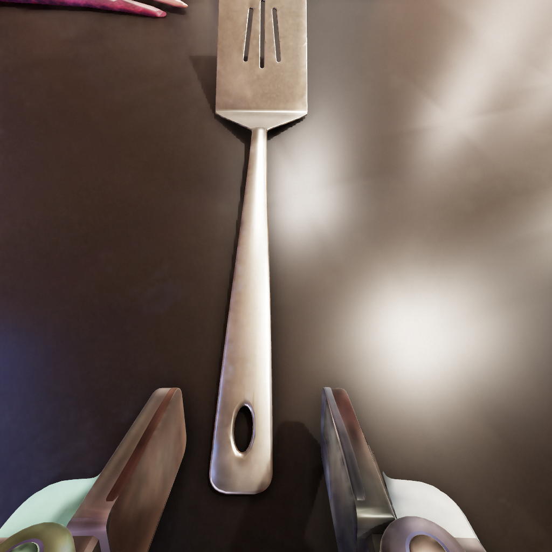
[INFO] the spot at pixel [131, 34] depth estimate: 0.236 m.
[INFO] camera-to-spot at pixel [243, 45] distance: 0.180 m.
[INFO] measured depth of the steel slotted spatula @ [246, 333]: 0.105 m.
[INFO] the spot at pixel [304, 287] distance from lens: 0.121 m.
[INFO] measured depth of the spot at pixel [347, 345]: 0.109 m.
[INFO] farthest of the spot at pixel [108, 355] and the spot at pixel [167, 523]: The spot at pixel [108, 355].
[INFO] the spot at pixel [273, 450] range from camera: 0.092 m.
